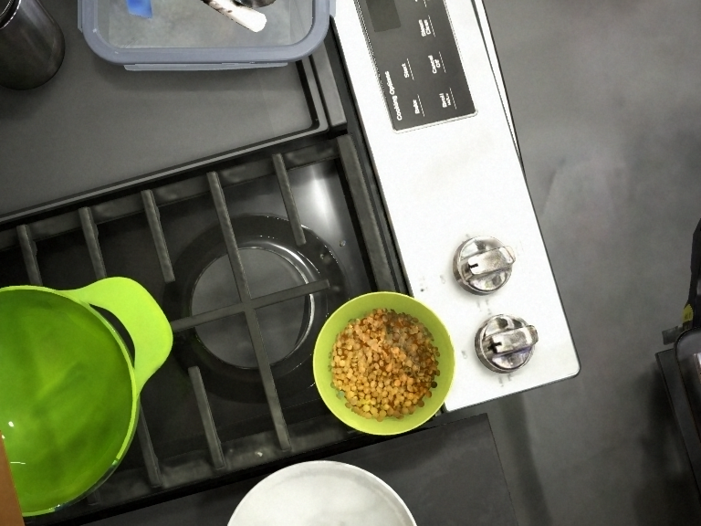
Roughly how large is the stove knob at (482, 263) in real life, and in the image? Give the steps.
Physical size ≈ 5.3 cm
Opposite edges: (468, 292), (495, 238)
Size in pixels = sqrt((495 - 468)^2 + (292 - 238)^2) = 60 px
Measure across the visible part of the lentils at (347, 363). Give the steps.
Physical size ≈ 3.9 cm
Opposite edges: (342, 390), (352, 346)
Size in pixels = sqrt((352 - 342)^2 + (390 - 346)^2) = 45 px
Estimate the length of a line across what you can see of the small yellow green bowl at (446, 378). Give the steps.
Physical size ≈ 11.9 cm
Opposite edges: (384, 292), (384, 434)
Size in pixels = 434 - 292 = 142 px
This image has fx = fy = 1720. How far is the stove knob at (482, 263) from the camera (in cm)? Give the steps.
Distance = focal length * physical size / size in pixels = 1720 * 5.3 / 60 = 151.9 cm
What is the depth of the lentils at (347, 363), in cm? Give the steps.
Distance = focal length * physical size / size in pixels = 1720 * 3.9 / 45 = 149.1 cm
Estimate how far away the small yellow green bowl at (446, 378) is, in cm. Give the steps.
Distance = focal length * physical size / size in pixels = 1720 * 11.9 / 142 = 144.1 cm
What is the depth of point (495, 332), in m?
1.497
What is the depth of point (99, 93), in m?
1.515
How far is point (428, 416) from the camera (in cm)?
142.8
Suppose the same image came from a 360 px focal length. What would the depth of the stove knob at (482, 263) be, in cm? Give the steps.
Distance = focal length * physical size / size in pixels = 360 * 5.3 / 60 = 31.8 cm
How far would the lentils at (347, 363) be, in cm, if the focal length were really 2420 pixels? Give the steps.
Distance = focal length * physical size / size in pixels = 2420 * 3.9 / 45 = 209.7 cm
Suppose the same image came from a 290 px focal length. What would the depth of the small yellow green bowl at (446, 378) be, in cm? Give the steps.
Distance = focal length * physical size / size in pixels = 290 * 11.9 / 142 = 24.3 cm
